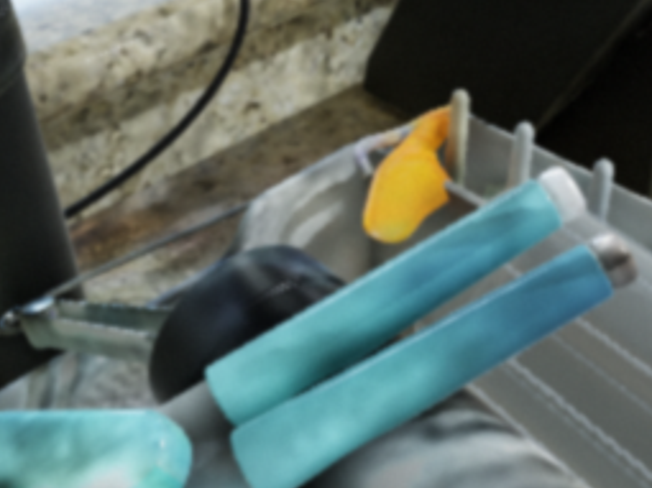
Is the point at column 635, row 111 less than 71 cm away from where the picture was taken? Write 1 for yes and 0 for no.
1
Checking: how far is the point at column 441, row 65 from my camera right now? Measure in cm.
59.9 cm
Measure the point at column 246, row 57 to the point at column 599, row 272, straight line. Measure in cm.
39.1 cm
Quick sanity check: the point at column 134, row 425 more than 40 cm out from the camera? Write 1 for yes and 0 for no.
0
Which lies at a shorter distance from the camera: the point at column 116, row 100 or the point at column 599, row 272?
The point at column 599, row 272
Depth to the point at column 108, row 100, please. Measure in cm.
58.1 cm
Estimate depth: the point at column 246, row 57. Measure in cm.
62.7 cm
